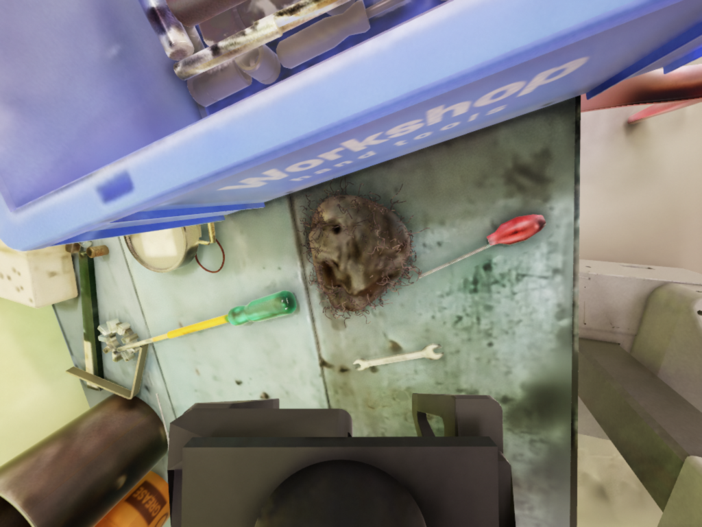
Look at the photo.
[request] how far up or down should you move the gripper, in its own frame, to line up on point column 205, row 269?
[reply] Up by 93 millimetres
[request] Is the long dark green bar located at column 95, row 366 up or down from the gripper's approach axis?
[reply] Down
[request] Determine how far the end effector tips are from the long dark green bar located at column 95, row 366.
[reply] About 406 millimetres
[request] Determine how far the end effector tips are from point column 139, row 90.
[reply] About 271 millimetres
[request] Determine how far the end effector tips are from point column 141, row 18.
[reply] About 335 millimetres
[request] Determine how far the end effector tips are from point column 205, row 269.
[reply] About 220 millimetres
